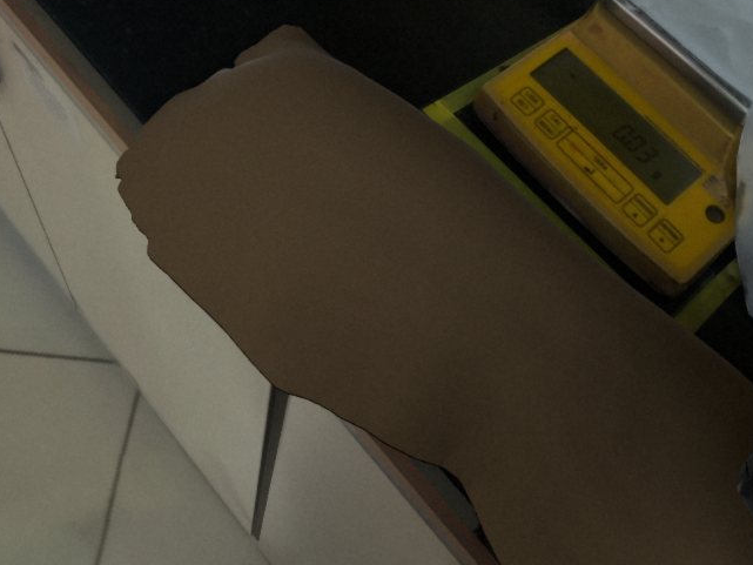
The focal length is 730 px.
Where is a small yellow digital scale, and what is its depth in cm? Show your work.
Location: (578, 120)
Opposite edges: (541, 45), (734, 230)
Apparent size = sqrt((734 - 541)**2 + (230 - 45)**2) = 267 px
Actual size ~ 15.9 cm
Depth = focal length * actual size / apparent size = 730 * 15.9 / 267 = 43.5 cm
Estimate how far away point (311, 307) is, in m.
0.334
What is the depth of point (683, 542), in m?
0.287
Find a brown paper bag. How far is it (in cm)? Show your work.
Location: (350, 317)
Opposite edges: (380, 440), (559, 227)
Apparent size = sqrt((559 - 380)**2 + (440 - 227)**2) = 278 px
Actual size ~ 13.0 cm
Depth = focal length * actual size / apparent size = 730 * 13.0 / 278 = 34.1 cm
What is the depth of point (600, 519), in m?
0.301
